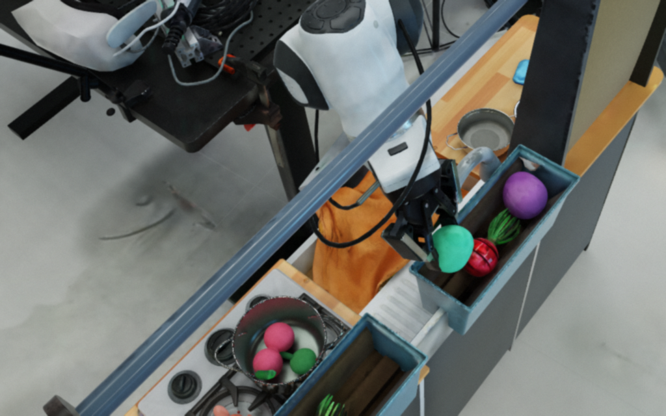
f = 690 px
nearer the camera? the green rounded toy at pixel (454, 242) or the spot at (583, 384)
Answer:
the green rounded toy at pixel (454, 242)
nearer the camera? the spot at (142, 405) or the spot at (160, 360)
Answer:
the spot at (160, 360)
nearer the camera? the spot at (313, 257) or the spot at (41, 65)
Answer:
the spot at (41, 65)
What depth does the camera see the purple ball at pixel (520, 201) at (millimetres)?
Answer:
approx. 942 mm
What depth does the camera see the spot at (626, 28) at (millimetres)?
Answer:
approx. 1023 mm
How far into the scene is the spot at (625, 17), counting from the camera (millimetres)?
Answer:
approx. 988 mm
distance from the purple ball at pixel (520, 201) to the green rounded toy at pixel (454, 242) (millimetres)?
Answer:
approx. 153 mm
Give an estimate of the distance between the spot at (142, 405) and the spot at (626, 28). In millimetres, please.
Answer:
approx. 902 mm
